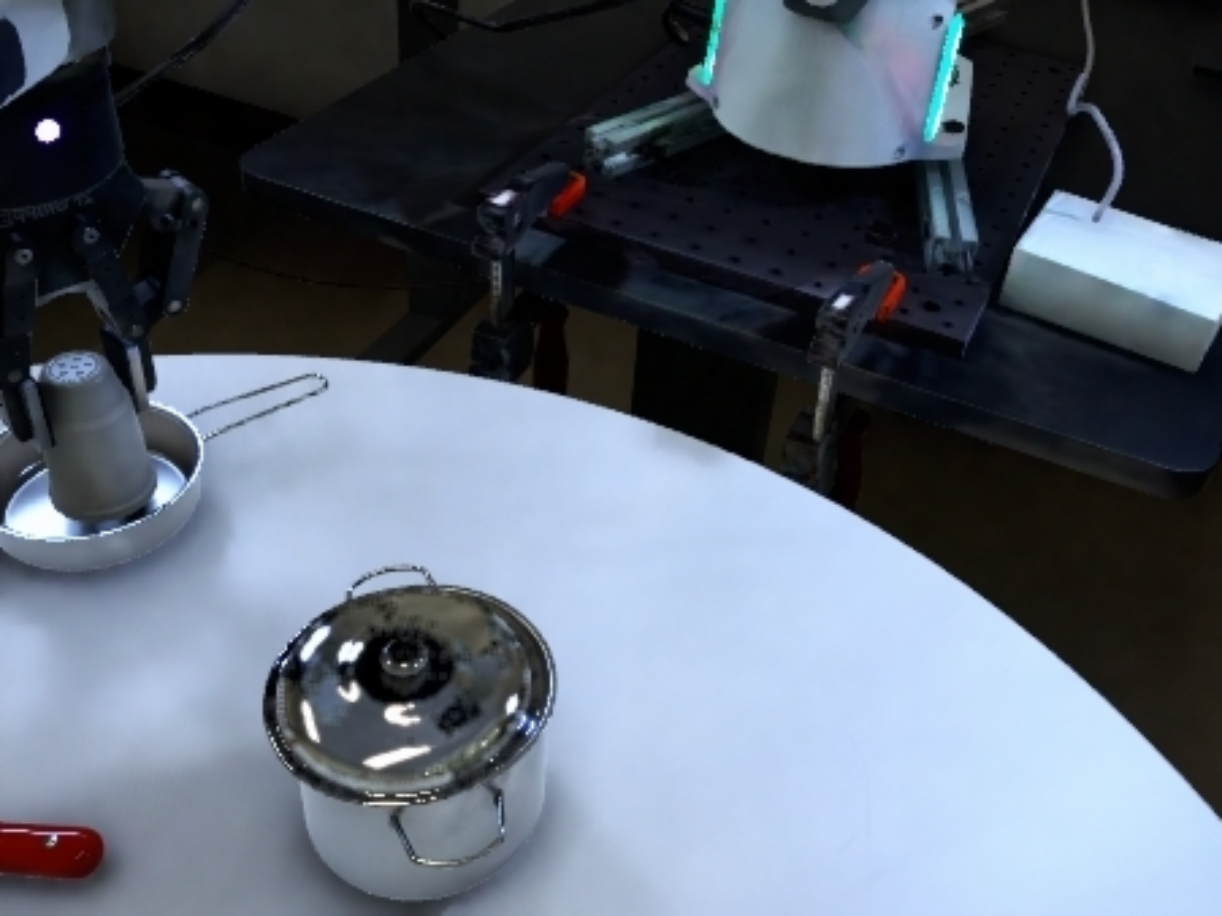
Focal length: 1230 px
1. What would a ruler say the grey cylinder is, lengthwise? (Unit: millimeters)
77 mm
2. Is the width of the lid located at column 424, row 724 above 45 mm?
yes
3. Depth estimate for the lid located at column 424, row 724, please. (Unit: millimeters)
407 mm
